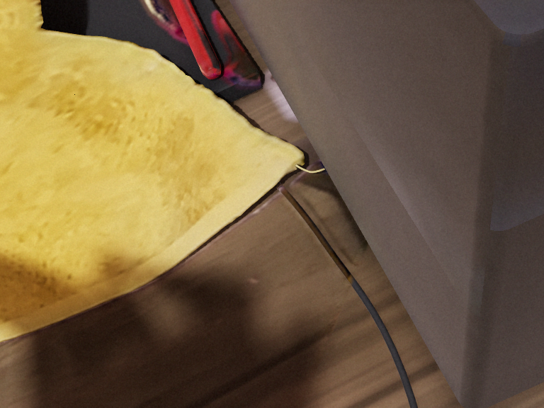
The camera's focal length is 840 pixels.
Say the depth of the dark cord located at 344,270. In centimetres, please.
About 34.4 cm
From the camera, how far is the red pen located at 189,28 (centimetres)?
About 40.8 cm
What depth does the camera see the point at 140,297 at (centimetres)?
About 35.5 cm
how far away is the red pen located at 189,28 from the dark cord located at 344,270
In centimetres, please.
About 14.8 cm
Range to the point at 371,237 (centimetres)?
About 32.7 cm
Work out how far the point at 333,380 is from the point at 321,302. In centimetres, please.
About 3.4 cm
